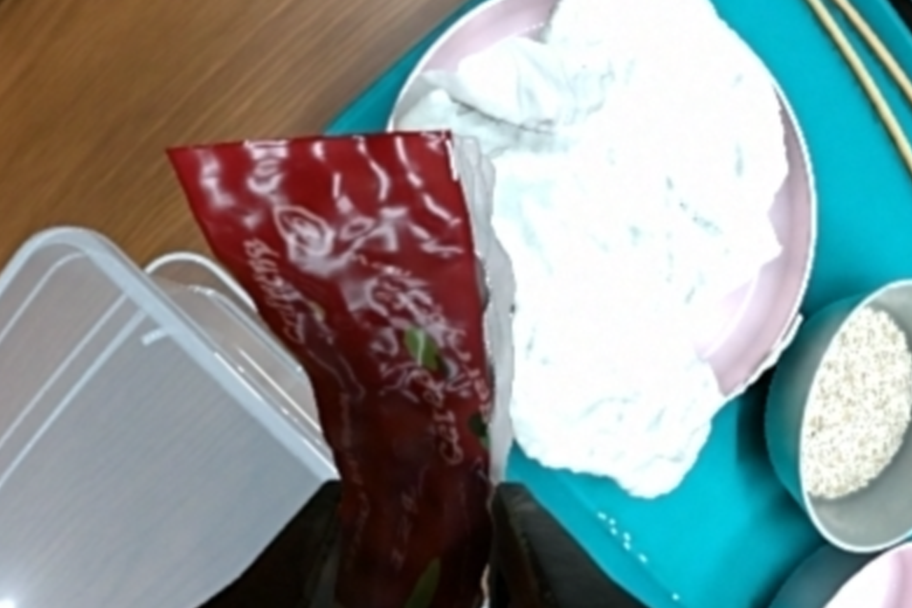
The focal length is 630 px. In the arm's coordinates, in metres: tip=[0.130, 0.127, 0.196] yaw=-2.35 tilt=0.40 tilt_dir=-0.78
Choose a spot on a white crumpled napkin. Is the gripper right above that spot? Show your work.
White crumpled napkin: pixel (676, 99)
Going straight down, the gripper lands at: (405, 370)
Gap right in the picture ≈ 0.099 m
Gap up in the picture ≈ 0.105 m
Picture right, in the arm's axes = (cos(yaw), sin(yaw)) = (cos(-2.35), sin(-2.35)) = (-0.703, -0.711)
Picture up, in the arm's axes = (-sin(yaw), cos(yaw)) = (0.711, -0.703)
Move = gap right × picture right + gap up × picture up = 0.099 × (-0.703, -0.711) + 0.105 × (0.711, -0.703) = (0.005, -0.144) m
Goal = tip + move = (0.130, 0.127) + (0.005, -0.144) = (0.135, -0.017) m
Distance to move = √(0.005² + (-0.144)²) = 0.144 m
Lined up (within 0.02 m)? 0.144 ≥ 0.02, so no
